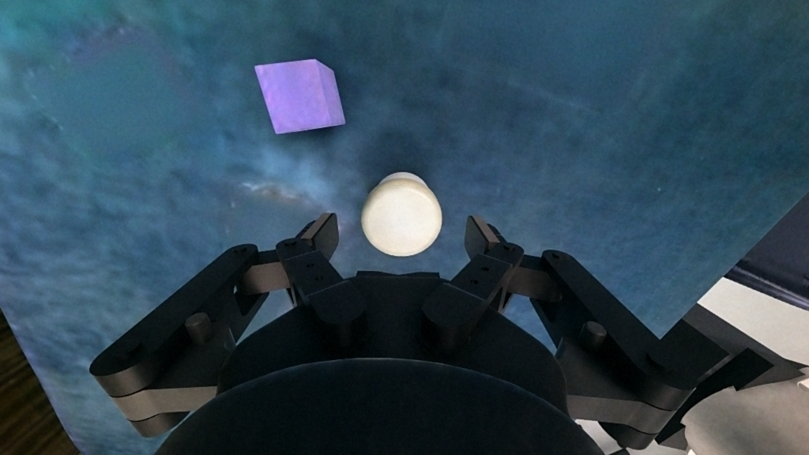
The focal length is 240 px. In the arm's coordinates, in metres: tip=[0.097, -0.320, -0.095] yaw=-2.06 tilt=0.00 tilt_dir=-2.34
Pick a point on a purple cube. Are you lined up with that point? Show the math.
Purple cube: pixel (315, 95)
Spot straight below the gripper: (402, 222)
Gap right in the image ≈ -0.052 m
Gap up in the image ≈ 0.074 m
Image right, in the arm's axes = (cos(yaw), sin(yaw)) = (cos(-2.06), sin(-2.06)) = (-0.470, -0.883)
Image up, in the arm's axes = (-sin(yaw), cos(yaw)) = (0.883, -0.470)
Move = gap right × image right + gap up × image up = -0.052 × (-0.470, -0.883) + 0.074 × (0.883, -0.470) = (0.090, 0.011) m
Goal = tip + move = (0.097, -0.320) + (0.090, 0.011) = (0.187, -0.309) m
Length of the move = √(0.090² + 0.011²) = 0.091 m
Lined up (within 0.02 m)? 0.091 ≥ 0.02, so no
